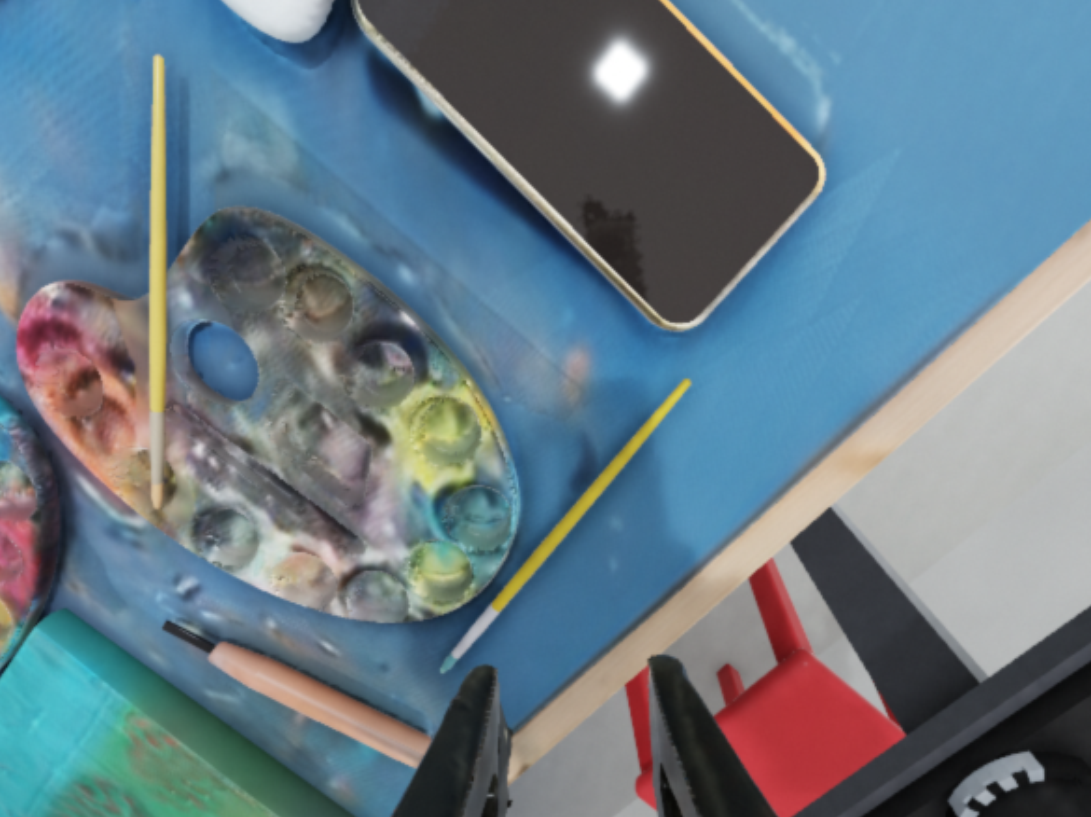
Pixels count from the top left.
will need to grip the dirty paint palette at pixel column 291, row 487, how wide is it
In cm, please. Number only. 17.7
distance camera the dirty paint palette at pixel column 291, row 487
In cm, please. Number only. 22.4
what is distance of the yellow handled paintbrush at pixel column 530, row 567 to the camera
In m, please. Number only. 0.223
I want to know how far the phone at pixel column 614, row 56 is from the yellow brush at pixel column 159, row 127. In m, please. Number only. 0.158
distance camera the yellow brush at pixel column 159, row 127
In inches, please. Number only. 7.3
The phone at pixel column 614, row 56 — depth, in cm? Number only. 16.8
